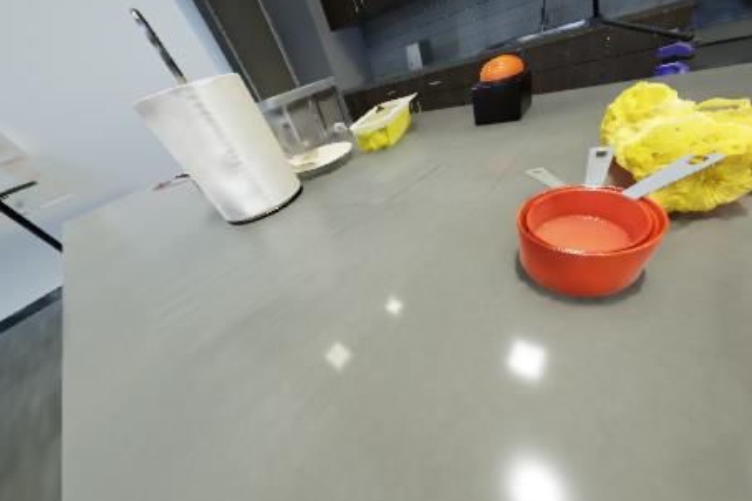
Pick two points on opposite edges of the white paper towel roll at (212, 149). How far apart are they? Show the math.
Actual size: about 15.9 cm
Edges: (185, 170), (261, 114)
Size in pixels = sqrt((261 - 185)^2 + (170 - 114)^2) = 94 px
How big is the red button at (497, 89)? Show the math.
Actual size: about 12.5 cm
Edges: (472, 93), (531, 85)
Size in pixels = sqrt((531 - 472)^2 + (93 - 85)^2) = 60 px
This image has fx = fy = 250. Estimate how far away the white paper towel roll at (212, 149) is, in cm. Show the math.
Distance = focal length * actual size / size in pixels = 250 * 15.9 / 94 = 42.3 cm
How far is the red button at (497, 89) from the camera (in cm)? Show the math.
Distance = focal length * actual size / size in pixels = 250 * 12.5 / 60 = 52.1 cm
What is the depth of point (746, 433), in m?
0.119
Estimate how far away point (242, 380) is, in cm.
21.5
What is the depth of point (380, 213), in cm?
38.1
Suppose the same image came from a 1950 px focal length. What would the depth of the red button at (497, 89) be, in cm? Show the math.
Distance = focal length * actual size / size in pixels = 1950 * 12.5 / 60 = 406.2 cm
